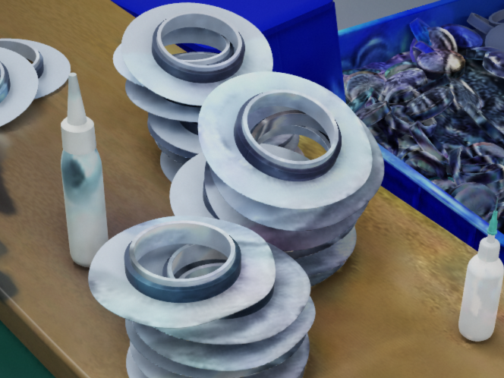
[request] How far does the glue bottle at (84, 205) lie from the point of view of this shot (cm)?
[reply] 91.4 centimetres
[request] What's the actual width across the white glue bottle at (475, 293) (cm)?
[reply] 2.3 centimetres
[request] What depth does the camera see the white glue bottle at (475, 293) at (cm)?
[reply] 87.9 centimetres
[request] Based on this photo, what's the distance between the glue bottle at (84, 205) and the white glue bottle at (475, 293) (cm)?
[reply] 25.9 centimetres
